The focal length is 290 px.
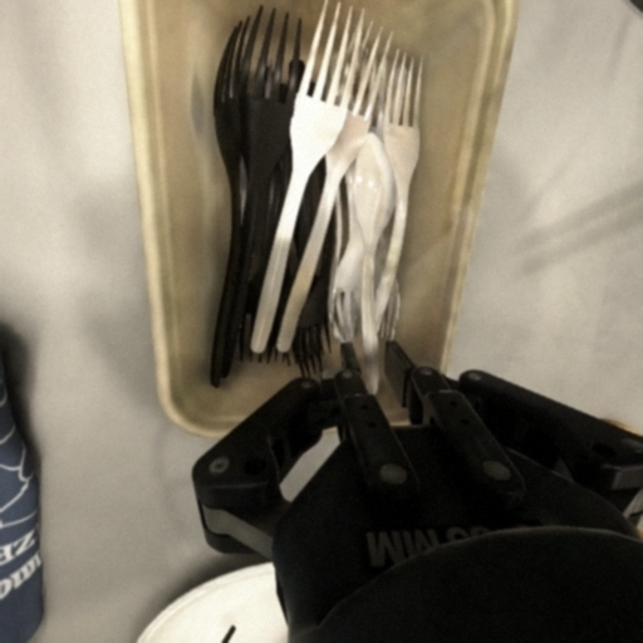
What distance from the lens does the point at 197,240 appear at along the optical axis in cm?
14.3

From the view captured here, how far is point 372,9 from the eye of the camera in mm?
130

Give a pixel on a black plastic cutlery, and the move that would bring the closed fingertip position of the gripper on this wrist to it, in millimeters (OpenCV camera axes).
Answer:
(232, 145), offset (-70, -105, -35)

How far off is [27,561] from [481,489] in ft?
1.004

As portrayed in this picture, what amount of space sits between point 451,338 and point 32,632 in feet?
1.224

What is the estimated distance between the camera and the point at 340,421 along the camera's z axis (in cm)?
12.4

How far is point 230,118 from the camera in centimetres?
13.2

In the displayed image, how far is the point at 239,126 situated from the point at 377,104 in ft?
0.269

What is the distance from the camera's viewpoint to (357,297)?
0.182 metres

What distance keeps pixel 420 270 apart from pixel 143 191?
138 millimetres

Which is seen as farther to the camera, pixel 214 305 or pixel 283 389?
pixel 214 305

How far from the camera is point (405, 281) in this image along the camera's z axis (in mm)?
175

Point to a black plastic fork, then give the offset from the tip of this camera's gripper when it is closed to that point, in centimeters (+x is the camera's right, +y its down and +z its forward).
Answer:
(263, 141), offset (-5.7, -11.0, -3.0)

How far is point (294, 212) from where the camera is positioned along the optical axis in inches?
5.64

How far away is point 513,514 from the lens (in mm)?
66

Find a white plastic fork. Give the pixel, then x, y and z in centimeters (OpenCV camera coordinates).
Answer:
(353, 266), at (1.9, -3.3, 17.1)

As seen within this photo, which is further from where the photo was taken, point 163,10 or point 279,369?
point 279,369

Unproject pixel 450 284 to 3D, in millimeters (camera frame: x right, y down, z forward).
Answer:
(68, -20, 151)

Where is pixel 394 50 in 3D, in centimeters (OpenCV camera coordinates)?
(3.8, -13.9, 14.8)

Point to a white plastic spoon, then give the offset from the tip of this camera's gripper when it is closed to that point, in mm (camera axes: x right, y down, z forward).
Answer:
(373, 163), offset (-1, -102, -25)
